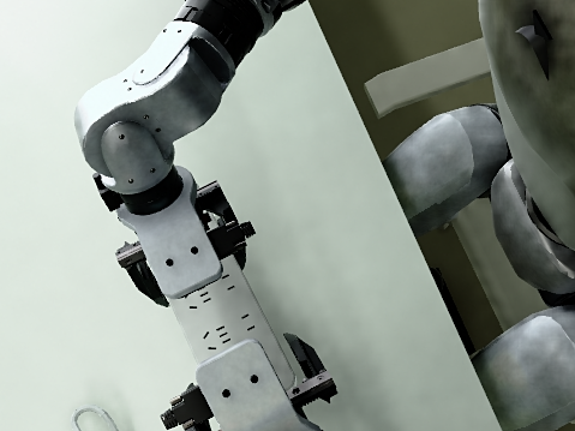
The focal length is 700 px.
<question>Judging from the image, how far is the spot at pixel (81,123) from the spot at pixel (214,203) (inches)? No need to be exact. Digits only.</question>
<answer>6</answer>
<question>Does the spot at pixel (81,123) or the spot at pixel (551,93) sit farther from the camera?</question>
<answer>spot at pixel (81,123)</answer>
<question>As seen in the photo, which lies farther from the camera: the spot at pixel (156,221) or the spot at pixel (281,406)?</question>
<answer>spot at pixel (156,221)</answer>
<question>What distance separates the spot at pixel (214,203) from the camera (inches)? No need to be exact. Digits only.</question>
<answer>23</answer>
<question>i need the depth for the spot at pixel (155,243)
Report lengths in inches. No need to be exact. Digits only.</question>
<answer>20</answer>
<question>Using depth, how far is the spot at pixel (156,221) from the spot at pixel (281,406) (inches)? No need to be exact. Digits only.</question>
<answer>7</answer>
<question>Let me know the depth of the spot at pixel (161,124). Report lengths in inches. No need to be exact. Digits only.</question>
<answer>19</answer>
